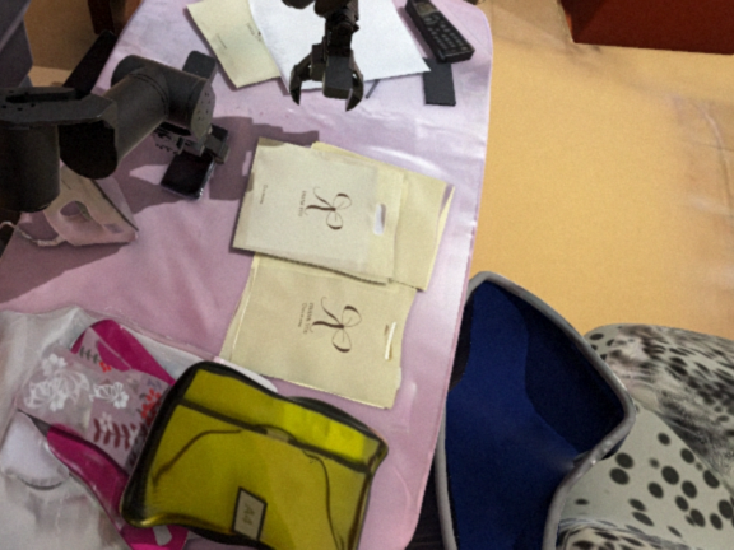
Seen from the camera, the cream gift bag @ column 306, row 211 lies at a depth of 1218 mm.
For point column 116, row 233 versus point column 449, row 47, the deeper object is point column 449, row 47.
Point column 391, row 264 has a depth from the camera of 1218 mm.
The 3D distance between point column 300, row 80 and point column 449, row 47 comes to 455 mm.
Seen from the camera, point column 63, row 350 lies at a depth of 994 mm.
The real-world distance between point column 321, row 335 and the cream gift bag @ column 306, row 211 is approximately 254 mm.
The distance between the camera and point column 321, row 335 comes out to 1137 mm.
From point column 116, row 233 to point column 391, row 264 it is 517 mm.
